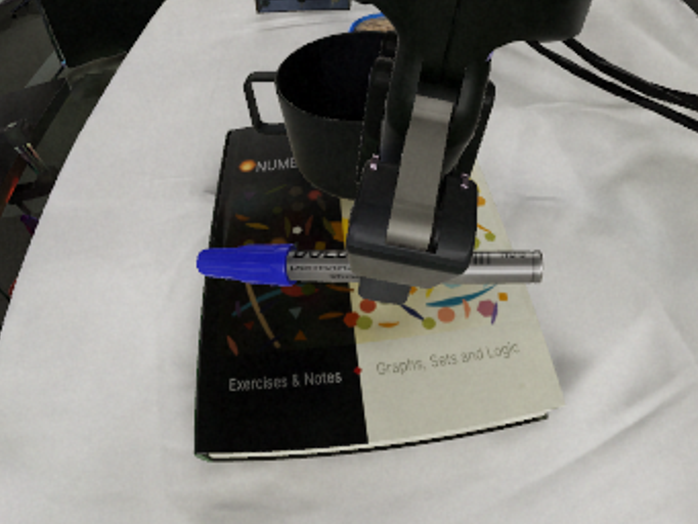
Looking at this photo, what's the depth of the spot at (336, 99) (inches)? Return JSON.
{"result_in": 14.6}
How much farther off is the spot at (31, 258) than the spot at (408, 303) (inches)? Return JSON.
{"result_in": 3.0}
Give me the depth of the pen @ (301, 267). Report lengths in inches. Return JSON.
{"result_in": 7.9}
